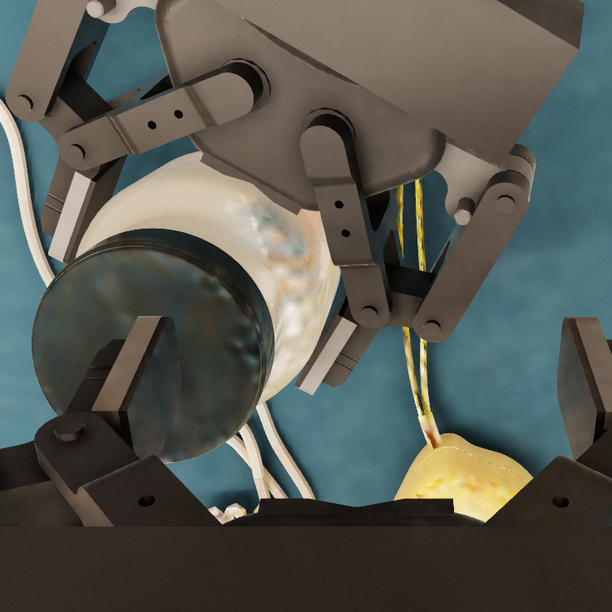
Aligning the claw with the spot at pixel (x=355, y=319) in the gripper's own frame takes 0.6 cm left and 2.9 cm down.
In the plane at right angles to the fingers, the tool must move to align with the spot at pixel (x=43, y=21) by 8.7 cm left and 5.7 cm up.
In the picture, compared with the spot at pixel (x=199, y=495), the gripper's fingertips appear higher.
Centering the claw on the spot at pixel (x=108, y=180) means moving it 8.2 cm left and 0.5 cm up.
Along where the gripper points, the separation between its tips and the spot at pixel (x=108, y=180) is 8.2 cm.
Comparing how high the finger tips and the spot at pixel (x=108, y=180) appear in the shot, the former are lower.
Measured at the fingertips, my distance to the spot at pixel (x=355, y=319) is 6.4 cm.
